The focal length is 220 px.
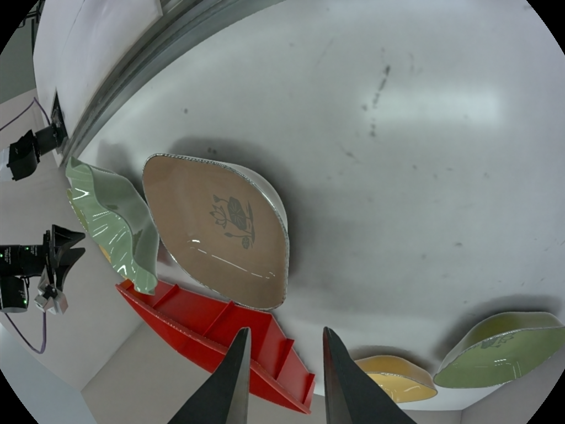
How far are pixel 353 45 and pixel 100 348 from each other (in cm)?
112.5

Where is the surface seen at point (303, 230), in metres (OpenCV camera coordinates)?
(0.016, 0.014, 0.165)

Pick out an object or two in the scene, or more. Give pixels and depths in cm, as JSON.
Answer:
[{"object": "green scalloped bowl", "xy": [99, 199], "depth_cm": 17.0}, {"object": "green dish", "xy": [484, 359], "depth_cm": 14.6}, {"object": "brown dish", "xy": [248, 226], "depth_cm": 18.7}]

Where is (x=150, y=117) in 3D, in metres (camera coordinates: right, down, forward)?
(-0.125, -0.090, 0.172)

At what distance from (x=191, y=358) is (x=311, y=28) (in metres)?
0.704

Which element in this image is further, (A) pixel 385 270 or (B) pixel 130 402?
(B) pixel 130 402

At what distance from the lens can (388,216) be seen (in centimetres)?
13.0

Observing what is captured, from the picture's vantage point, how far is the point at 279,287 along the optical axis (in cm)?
18.3

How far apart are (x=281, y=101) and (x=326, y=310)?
0.192 metres

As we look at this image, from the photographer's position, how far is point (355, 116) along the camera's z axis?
0.353 feet

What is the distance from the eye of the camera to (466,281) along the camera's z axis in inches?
4.84

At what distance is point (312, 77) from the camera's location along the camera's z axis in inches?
4.14

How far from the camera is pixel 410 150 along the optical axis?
10.3 centimetres

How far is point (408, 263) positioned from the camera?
140 millimetres

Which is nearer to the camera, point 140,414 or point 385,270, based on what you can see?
point 385,270

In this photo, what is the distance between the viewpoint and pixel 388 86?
0.091m

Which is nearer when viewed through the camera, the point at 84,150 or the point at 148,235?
the point at 148,235

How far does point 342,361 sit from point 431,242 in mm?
96
